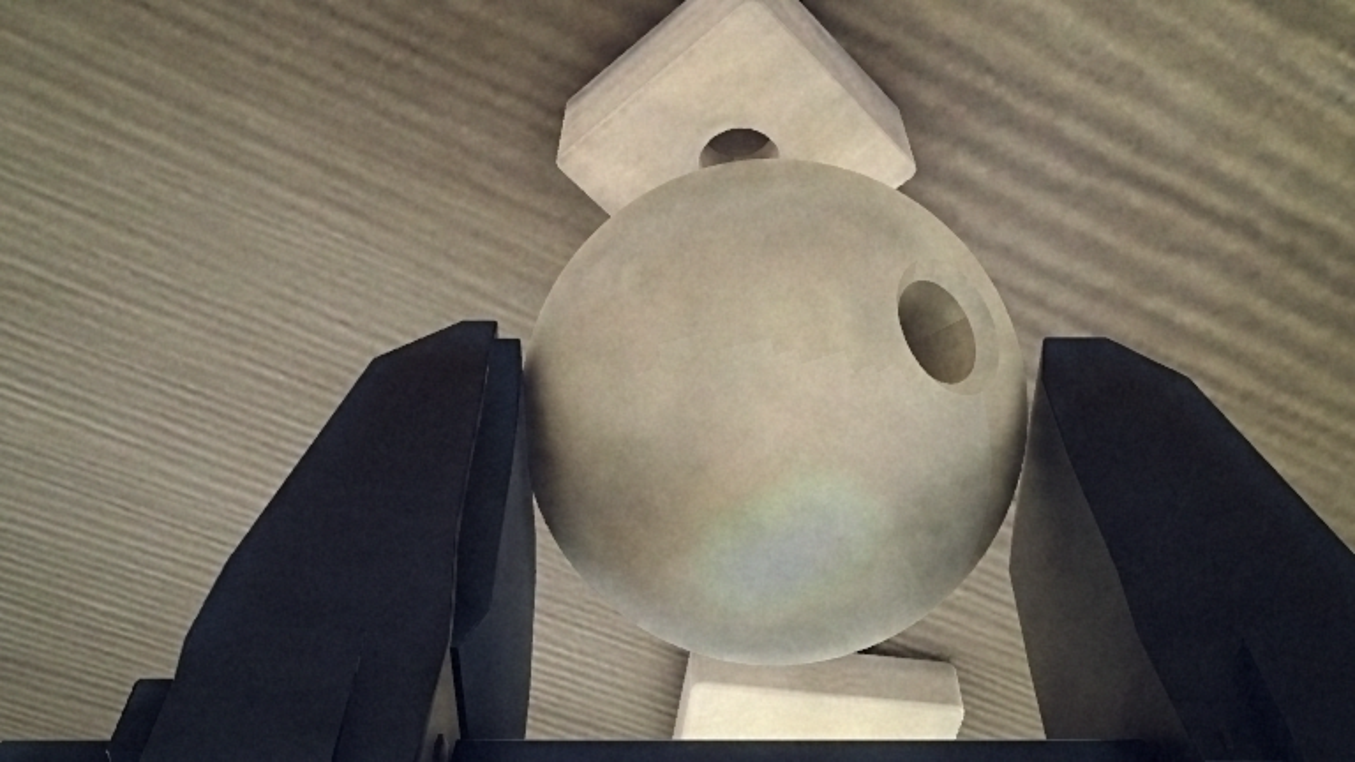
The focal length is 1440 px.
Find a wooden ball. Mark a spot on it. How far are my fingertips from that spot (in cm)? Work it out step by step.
Where the fingertips would meet: at (774, 436), depth ≈ 12.4 cm
Wooden ball: at (835, 482), depth ≈ 10.3 cm
Ahead = object depth - fingertip depth = 10.3 - 12.4 = -2.1 cm
Right of the fingertips ≈ 0.3 cm
Down from the fingertips ≈ 0.3 cm
Total distance = sqrt(ahead^2 + right^2 + down^2) = sqrt((-2.1)^2 + 0.3^2 + 0.3^2) = 2.1 cm
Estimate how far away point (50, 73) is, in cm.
17.8
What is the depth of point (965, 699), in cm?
23.8
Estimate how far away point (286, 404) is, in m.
0.21
